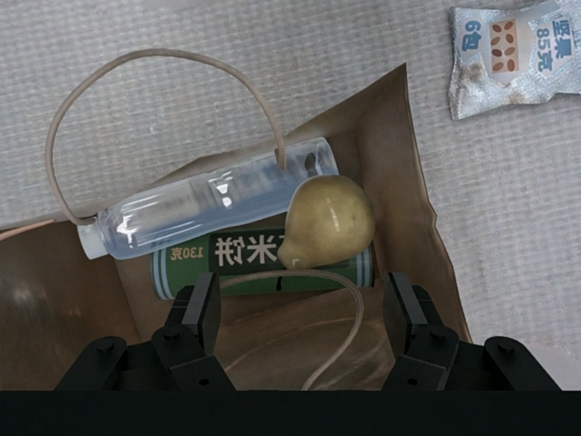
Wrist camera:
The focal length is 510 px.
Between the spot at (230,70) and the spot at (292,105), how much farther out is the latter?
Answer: Approx. 30.2 cm
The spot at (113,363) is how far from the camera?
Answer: Approx. 14.1 cm
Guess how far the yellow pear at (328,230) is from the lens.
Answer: Approx. 40.8 cm
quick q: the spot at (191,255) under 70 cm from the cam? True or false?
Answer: True
